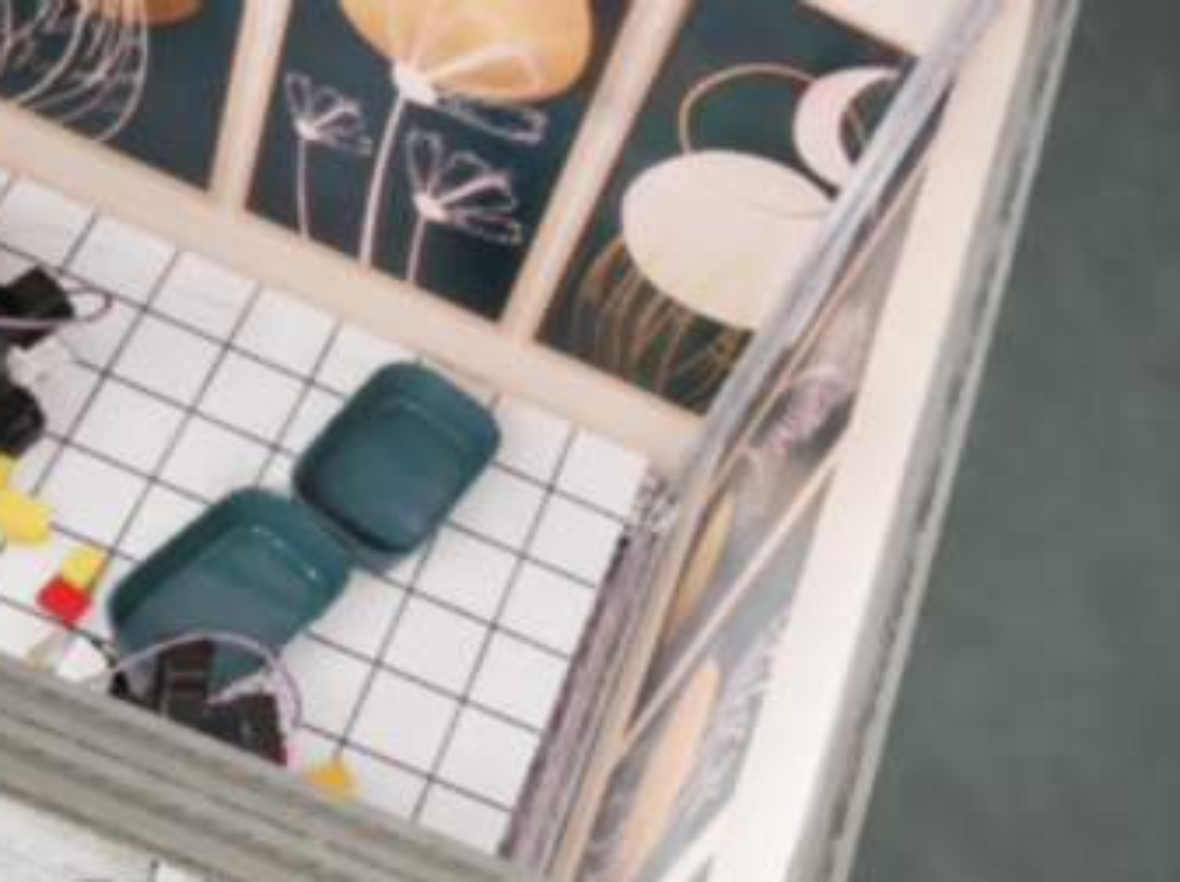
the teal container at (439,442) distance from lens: 8 feet
